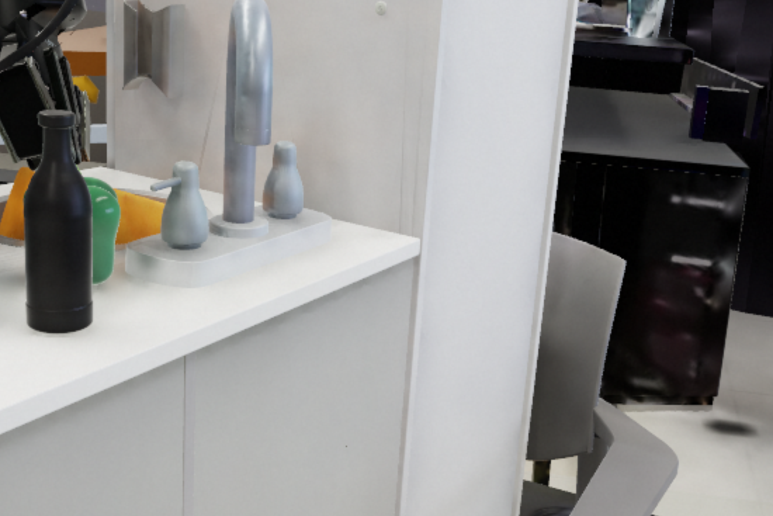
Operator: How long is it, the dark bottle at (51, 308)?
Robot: 4.3 in
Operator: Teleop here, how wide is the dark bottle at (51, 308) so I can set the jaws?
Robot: 1.2 in
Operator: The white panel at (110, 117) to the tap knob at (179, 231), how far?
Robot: 11.8 in
